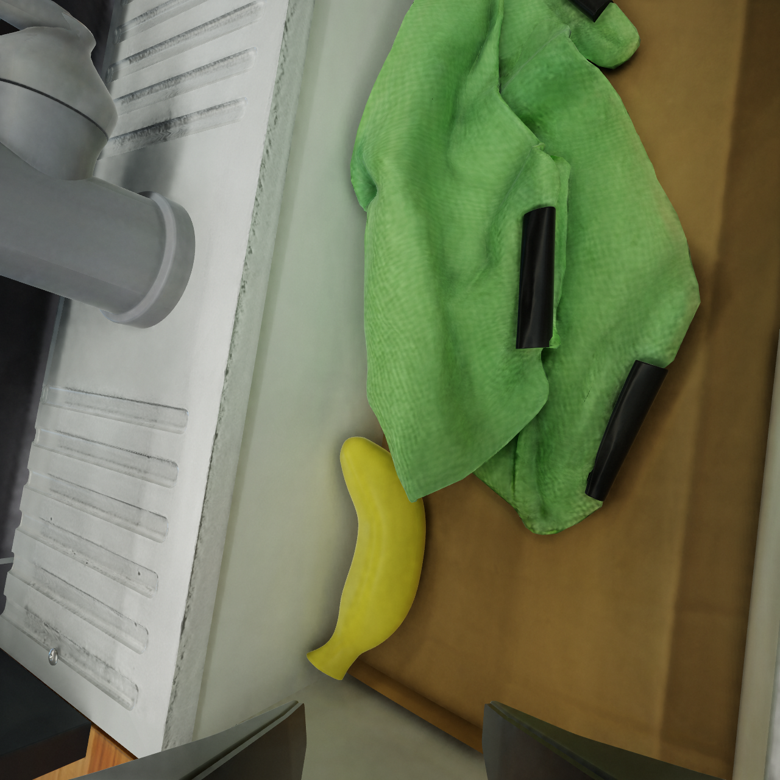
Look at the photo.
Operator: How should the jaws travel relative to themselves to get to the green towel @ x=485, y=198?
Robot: The move that takes the tool tip to the green towel, in its own frame, is 37 mm right, 108 mm up and 138 mm forward.
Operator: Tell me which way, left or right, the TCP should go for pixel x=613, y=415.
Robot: The side of the gripper that pixel x=613, y=415 is on is the right.
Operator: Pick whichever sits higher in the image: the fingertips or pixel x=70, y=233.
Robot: In the image, pixel x=70, y=233 appears higher than the fingertips.
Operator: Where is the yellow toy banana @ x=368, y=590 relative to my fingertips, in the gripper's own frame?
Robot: In the gripper's own frame, the offset from the fingertips to the yellow toy banana @ x=368, y=590 is 9 mm left, 39 mm down and 89 mm forward.
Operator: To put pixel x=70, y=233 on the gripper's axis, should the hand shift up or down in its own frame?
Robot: In the gripper frame, the vertical direction toward pixel x=70, y=233 is up.
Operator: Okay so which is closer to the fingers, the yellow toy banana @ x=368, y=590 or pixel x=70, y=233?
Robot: Between pixel x=70, y=233 and the yellow toy banana, the end-of-arm tool is nearest to the yellow toy banana.
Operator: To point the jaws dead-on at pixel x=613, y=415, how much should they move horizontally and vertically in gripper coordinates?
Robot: The alignment correction needed for pixel x=613, y=415 in the end effector's frame is 73 mm right and 38 mm up.
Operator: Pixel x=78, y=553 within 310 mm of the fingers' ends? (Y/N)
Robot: Y.
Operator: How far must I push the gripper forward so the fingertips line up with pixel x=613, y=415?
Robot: Measured along the approach axis, the fingertips are short of pixel x=613, y=415 by 79 mm.
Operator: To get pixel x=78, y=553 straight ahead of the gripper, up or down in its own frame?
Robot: For pointing at pixel x=78, y=553, the required vertical shift in the gripper's own frame is down.
